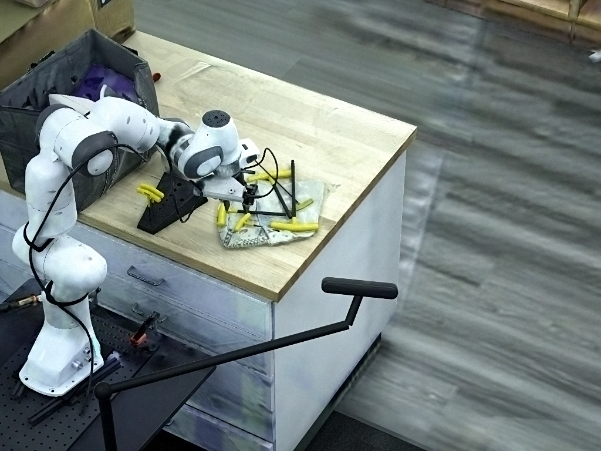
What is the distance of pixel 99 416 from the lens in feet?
11.564

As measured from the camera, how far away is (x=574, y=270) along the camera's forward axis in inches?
197.72

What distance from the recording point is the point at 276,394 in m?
3.993

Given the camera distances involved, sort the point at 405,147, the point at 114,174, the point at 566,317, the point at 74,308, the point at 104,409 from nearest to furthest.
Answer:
the point at 104,409 → the point at 74,308 → the point at 114,174 → the point at 405,147 → the point at 566,317

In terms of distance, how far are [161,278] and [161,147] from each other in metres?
0.497

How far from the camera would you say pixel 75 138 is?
317.0 centimetres

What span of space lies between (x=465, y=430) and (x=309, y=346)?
687mm

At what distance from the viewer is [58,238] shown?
133.03 inches

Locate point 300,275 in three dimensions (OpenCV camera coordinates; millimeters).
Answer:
(-1, 132, 3779)

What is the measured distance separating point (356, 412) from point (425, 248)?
2.685ft

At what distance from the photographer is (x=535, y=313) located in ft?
15.950

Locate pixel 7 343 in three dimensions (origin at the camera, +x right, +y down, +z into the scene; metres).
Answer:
(-0.764, 0.307, 3.704)

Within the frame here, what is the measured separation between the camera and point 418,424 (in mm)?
4496

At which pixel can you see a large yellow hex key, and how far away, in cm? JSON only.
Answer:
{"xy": [285, 226], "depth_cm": 383.8}

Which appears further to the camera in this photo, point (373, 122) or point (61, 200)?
point (373, 122)

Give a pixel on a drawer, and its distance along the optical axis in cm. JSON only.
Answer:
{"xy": [239, 377], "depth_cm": 398.6}

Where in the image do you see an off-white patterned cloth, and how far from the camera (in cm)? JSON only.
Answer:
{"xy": [247, 235], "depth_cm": 381.3}

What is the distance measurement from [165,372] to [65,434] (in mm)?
426

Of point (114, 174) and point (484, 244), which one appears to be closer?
point (114, 174)

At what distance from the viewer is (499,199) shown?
5.309 m
